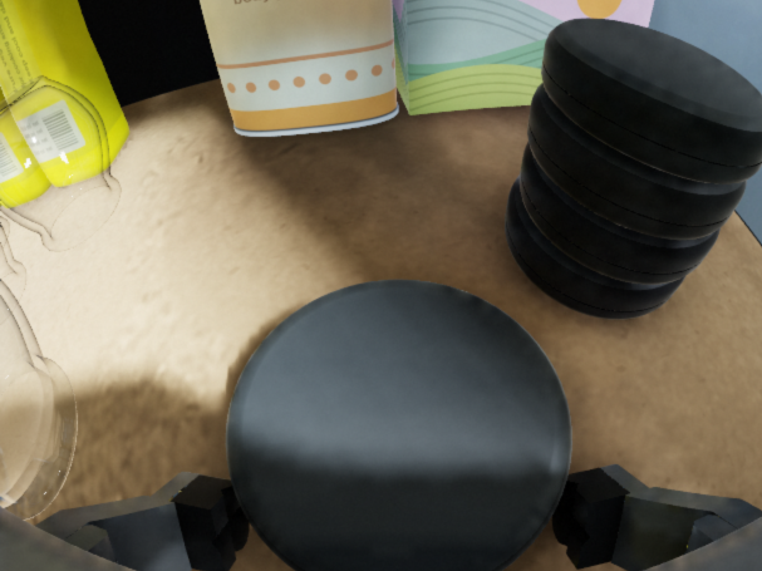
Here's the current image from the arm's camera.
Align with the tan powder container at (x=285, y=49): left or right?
left
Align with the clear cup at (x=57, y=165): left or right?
left
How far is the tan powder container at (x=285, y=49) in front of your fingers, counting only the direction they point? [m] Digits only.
0.08
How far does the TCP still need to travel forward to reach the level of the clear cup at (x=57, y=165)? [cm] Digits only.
4
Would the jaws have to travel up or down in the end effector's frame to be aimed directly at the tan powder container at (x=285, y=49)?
up
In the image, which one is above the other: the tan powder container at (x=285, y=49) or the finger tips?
the tan powder container at (x=285, y=49)
